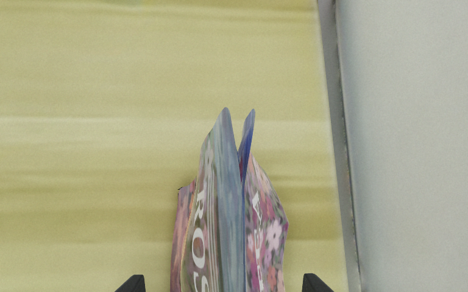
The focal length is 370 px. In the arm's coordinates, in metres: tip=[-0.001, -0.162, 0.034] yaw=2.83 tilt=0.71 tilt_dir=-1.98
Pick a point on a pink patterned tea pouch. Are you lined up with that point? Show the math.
Pink patterned tea pouch: pixel (223, 208)
Where the gripper would land if lowered straight down: (216, 283)
Error right in the picture ≈ 0.003 m
Error up in the picture ≈ 0.027 m
Picture right, in the arm's axes = (cos(yaw), sin(yaw)) = (cos(2.83), sin(2.83)) = (-0.952, 0.307)
Picture up, in the arm's axes = (-sin(yaw), cos(yaw)) = (-0.307, -0.952)
Move = error right × picture right + error up × picture up = 0.003 × (-0.952, 0.307) + 0.027 × (-0.307, -0.952) = (-0.011, -0.025) m
Target = tip + move = (-0.001, -0.162) + (-0.011, -0.025) = (-0.012, -0.187) m
Length of the move = √((-0.011)² + (-0.025)²) = 0.027 m
Lined up (within 0.02 m)? 0.027 ≥ 0.02, so no
